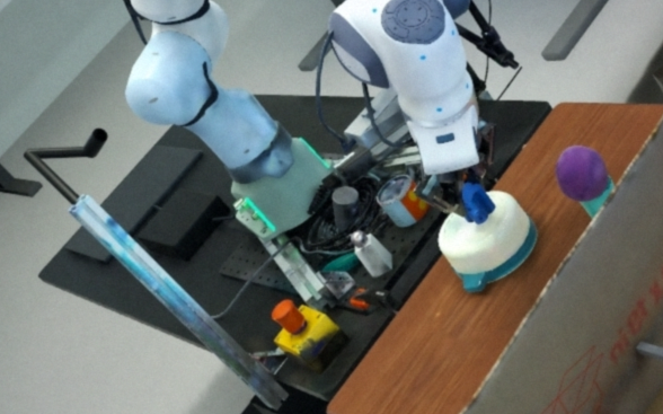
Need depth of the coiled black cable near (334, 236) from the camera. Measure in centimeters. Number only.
183
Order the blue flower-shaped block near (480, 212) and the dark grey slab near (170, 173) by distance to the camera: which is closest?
blue flower-shaped block
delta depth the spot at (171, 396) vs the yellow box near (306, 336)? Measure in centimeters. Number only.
162
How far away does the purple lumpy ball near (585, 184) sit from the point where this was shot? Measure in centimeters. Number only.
139
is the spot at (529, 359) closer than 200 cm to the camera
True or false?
True.
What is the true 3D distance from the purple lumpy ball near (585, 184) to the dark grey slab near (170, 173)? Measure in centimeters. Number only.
132
